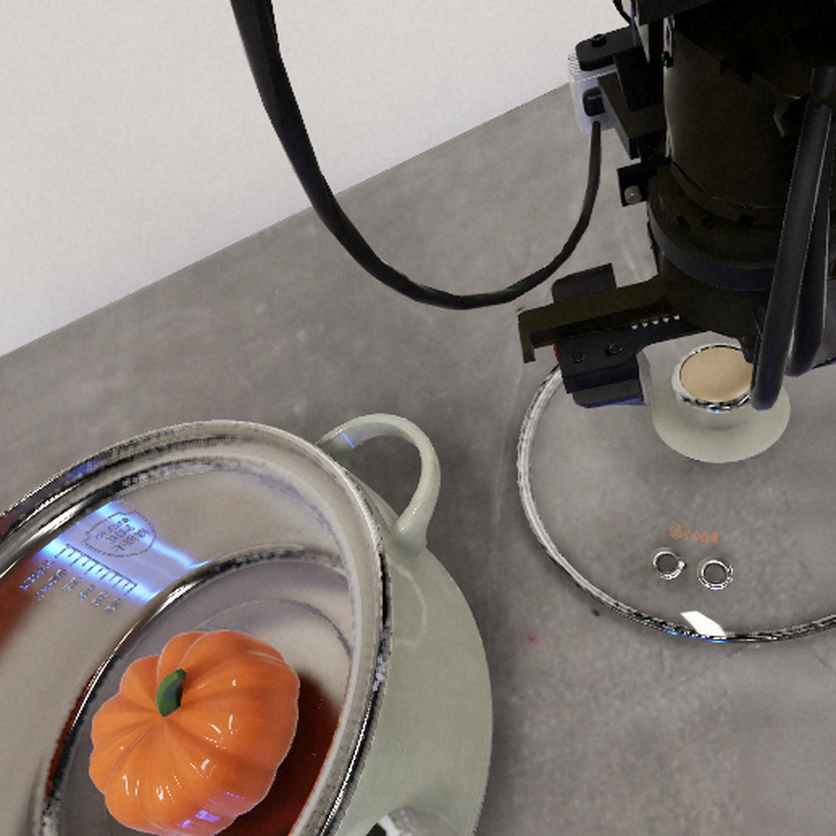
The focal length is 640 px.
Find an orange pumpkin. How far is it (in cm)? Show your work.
Position in the image: (188, 714)
Opposite edges: (92, 727), (293, 737)
Apparent size = √((293 − 92)² + (737 − 727)²) = 201 px
Real size ≈ 7.8 cm
Depth = focal length × real size ÷ apparent size = 640 × 7.8 ÷ 201 = 24.8 cm
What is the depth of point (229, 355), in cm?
55.2
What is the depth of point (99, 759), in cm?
24.5
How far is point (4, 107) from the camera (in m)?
0.52
